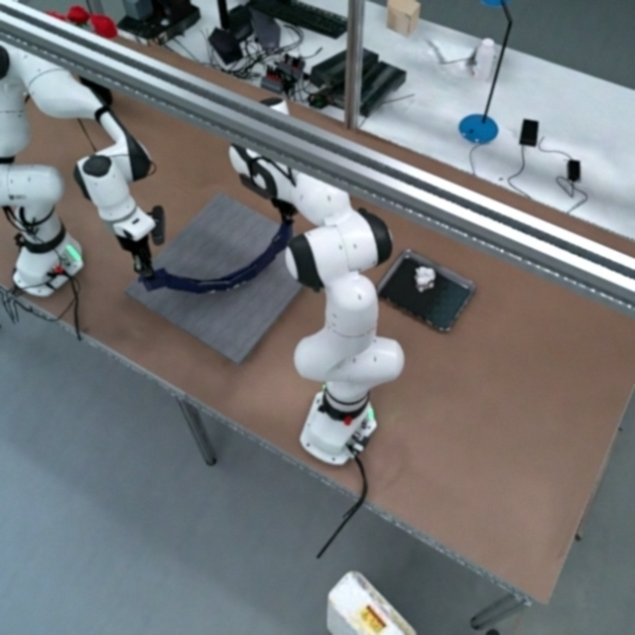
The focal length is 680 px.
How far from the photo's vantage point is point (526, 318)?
81.59 inches

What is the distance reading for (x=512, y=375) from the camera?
1.979 meters

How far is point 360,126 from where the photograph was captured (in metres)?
2.502

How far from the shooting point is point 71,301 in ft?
6.949

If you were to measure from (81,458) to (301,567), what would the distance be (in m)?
0.948

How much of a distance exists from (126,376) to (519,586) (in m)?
1.775

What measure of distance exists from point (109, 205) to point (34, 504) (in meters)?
1.496

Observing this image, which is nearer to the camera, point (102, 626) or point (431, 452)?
point (431, 452)

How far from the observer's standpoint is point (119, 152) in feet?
5.376

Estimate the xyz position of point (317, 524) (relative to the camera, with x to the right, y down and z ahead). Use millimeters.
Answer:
(2, 765, 2528)

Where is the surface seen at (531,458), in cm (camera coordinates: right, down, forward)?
(58.0, 38.4, 185.5)

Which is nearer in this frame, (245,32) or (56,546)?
(56,546)

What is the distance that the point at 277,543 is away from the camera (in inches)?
98.25

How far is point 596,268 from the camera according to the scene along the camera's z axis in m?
0.677

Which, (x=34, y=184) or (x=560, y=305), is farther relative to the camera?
(x=560, y=305)

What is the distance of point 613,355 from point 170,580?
65.96 inches

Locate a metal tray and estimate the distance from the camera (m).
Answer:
(453, 297), 2.111 m

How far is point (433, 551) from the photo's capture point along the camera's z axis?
97.51 inches
